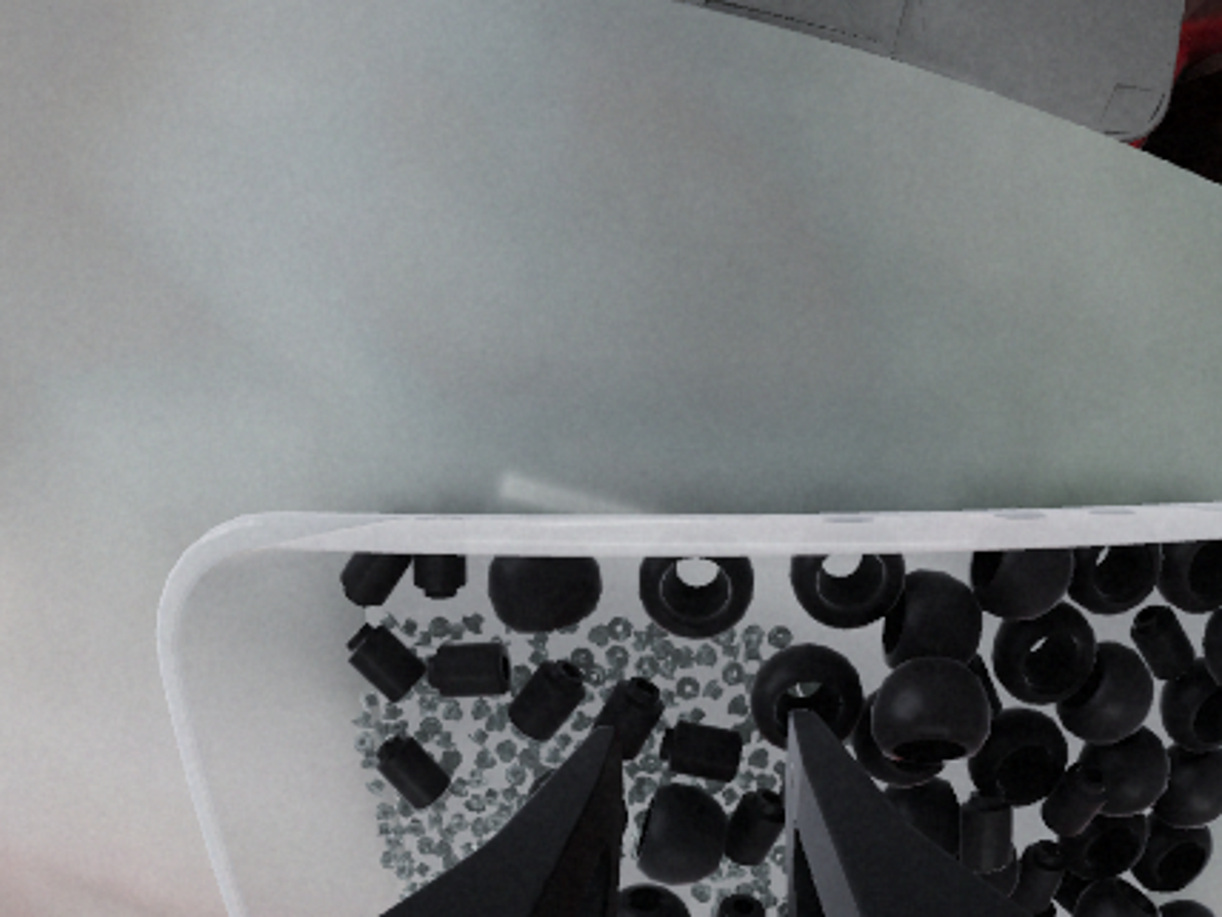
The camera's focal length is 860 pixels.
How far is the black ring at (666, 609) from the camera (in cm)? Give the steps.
Physical size ≈ 1.7 cm
Edges: (639, 598), (753, 598)
Apparent size = 753 - 639 = 114 px
Depth = focal length × physical size / apparent size = 860 × 1.7 / 114 = 12.8 cm
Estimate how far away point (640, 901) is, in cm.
14.3
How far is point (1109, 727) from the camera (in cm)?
12.3
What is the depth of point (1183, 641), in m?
0.13
